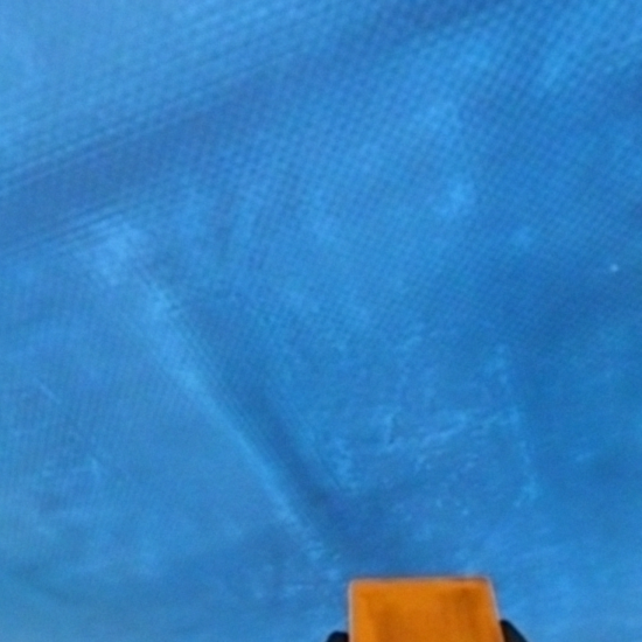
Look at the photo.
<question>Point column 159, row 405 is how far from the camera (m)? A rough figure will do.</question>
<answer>0.16 metres.</answer>
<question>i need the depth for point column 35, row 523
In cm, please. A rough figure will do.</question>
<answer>19 centimetres.</answer>
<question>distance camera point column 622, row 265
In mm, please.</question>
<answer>130 millimetres.</answer>
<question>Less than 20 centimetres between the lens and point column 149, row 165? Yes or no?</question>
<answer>Yes.</answer>
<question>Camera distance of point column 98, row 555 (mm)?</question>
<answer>203 millimetres.</answer>
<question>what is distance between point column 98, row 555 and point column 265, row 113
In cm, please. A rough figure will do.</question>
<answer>17 centimetres.</answer>
